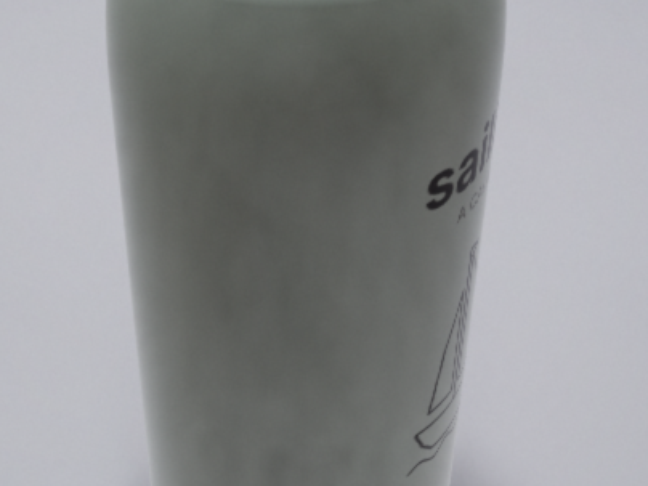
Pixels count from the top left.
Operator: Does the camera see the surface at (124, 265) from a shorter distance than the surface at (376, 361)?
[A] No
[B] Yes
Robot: A
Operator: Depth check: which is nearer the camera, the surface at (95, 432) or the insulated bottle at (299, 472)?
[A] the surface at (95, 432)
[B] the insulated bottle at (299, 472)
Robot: B
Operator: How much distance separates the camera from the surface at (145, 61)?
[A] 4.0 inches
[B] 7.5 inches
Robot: B
